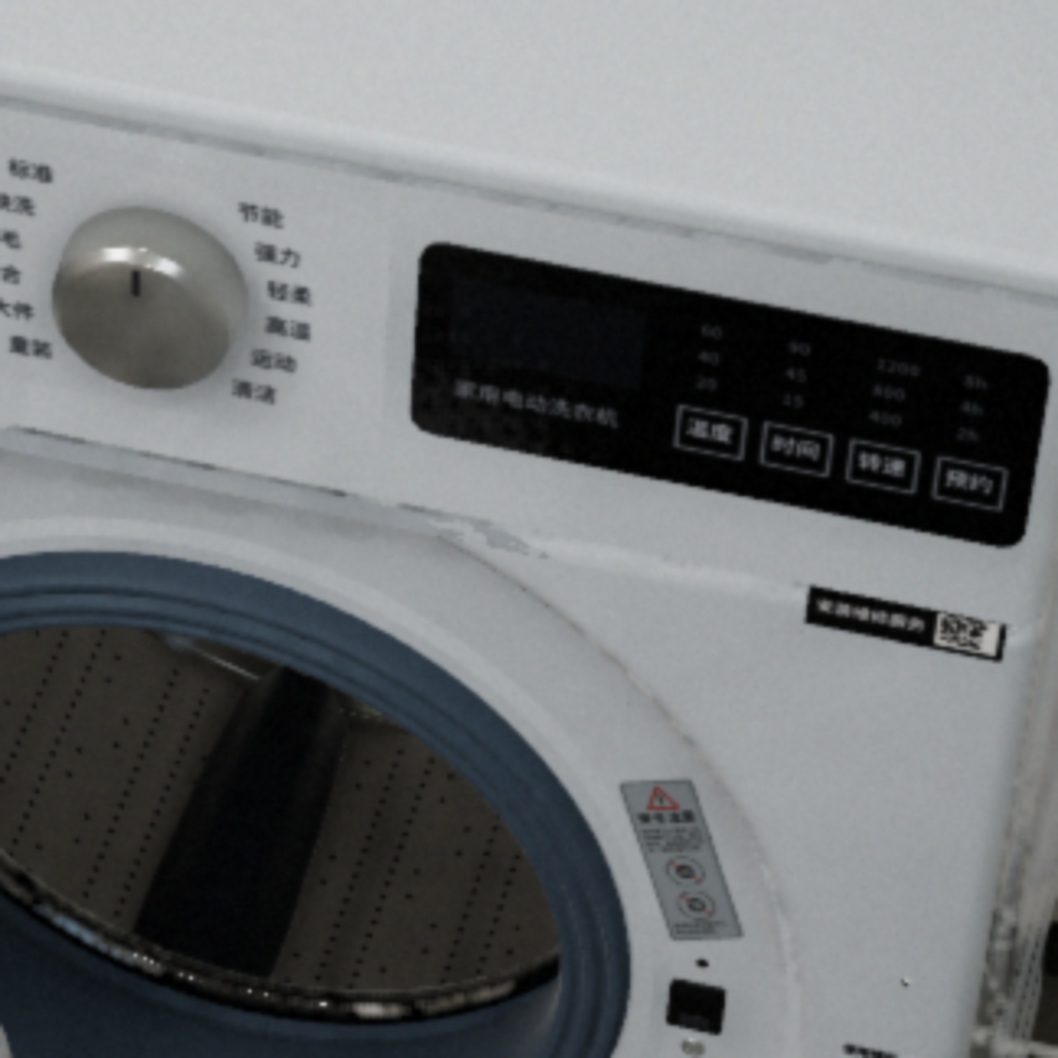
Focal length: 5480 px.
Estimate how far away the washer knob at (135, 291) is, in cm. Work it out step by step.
True size ≈ 6.4 cm
Opposite edges: (62, 255), (234, 341)
Size in the image = √((234 - 62)² + (341 - 255)²) = 192 px
Distance from the camera = focal length × true size / size in the image = 5480 × 6.4 / 192 = 182.7 cm
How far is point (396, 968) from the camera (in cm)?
238.1
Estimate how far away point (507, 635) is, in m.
1.932
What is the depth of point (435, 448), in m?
1.855
